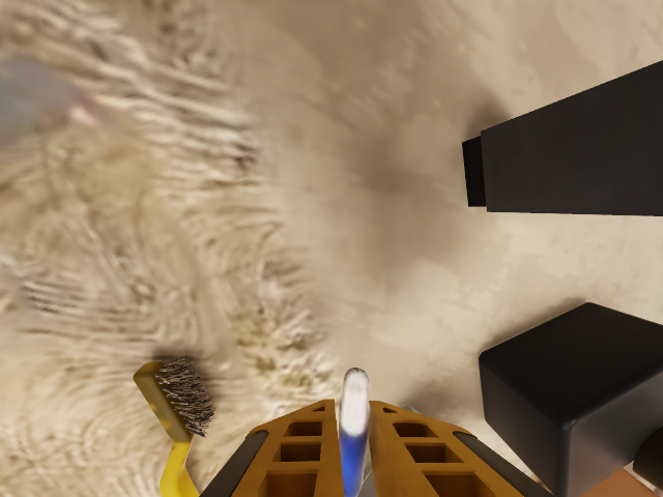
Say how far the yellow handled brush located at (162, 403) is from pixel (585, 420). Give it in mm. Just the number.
214
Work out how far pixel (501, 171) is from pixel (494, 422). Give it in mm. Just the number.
187
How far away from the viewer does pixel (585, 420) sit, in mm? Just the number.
105
